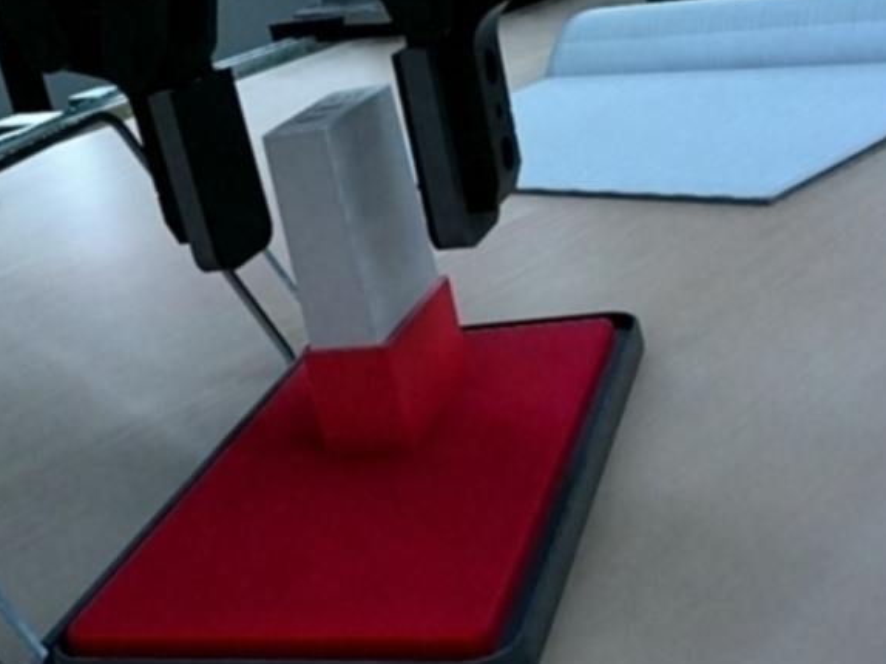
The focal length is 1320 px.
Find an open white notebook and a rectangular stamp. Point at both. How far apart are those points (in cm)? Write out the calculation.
Open white notebook: at (630, 77), depth: about 56.4 cm
Rectangular stamp: at (388, 383), depth: about 24.6 cm
Difference across the image: about 14.4 cm
Depth difference = 56.4 - 24.6 = 31.8 cm
Straight-line distance = sqrt(difference across the image^2 + depth difference^2) = sqrt(14.4^2 + 31.8^2) = 34.9 cm
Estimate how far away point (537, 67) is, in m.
0.659
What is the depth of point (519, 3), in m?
0.875
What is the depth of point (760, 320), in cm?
29.0
